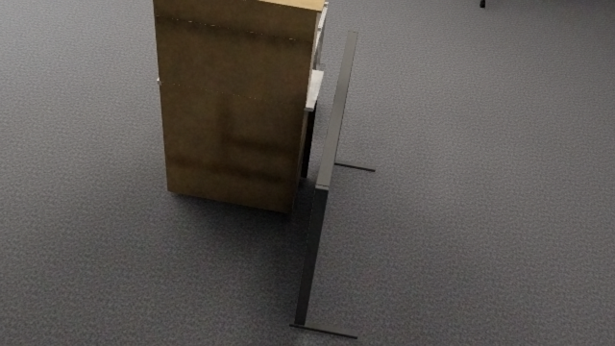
(1) Please verify whether the lens is less than 20 feet from point [43, 113].
Solution: Yes.
(2) When you look at this photo, can you tell me which of the two, point [137, 76] or point [412, 273], is positioned farther away from the camera that took it?
Solution: point [137, 76]
(3) delta depth point [426, 250] vs point [26, 287] (feet)? Leave out the unit.
Solution: 1.2
(4) Estimate depth: point [253, 237]. Report lengths in feet. Leave out the unit.
Solution: 9.0
(5) Tell me the distance from the viewpoint to point [475, 276]. Report lengths in feet. Leave out the unit.
Solution: 8.9
